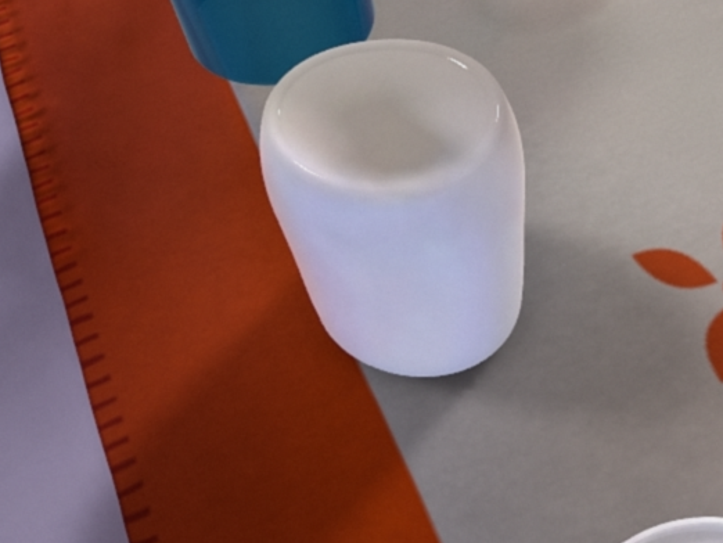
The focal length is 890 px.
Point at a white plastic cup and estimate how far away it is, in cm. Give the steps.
Pixel: (436, 220)
Edges: (273, 207), (524, 207)
Apparent size = 524 − 273 = 251 px
True size ≈ 5.9 cm
Depth = focal length × true size ÷ apparent size = 890 × 5.9 ÷ 251 = 20.9 cm
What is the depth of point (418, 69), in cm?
20.3
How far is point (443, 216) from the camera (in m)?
0.190
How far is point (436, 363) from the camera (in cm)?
25.1
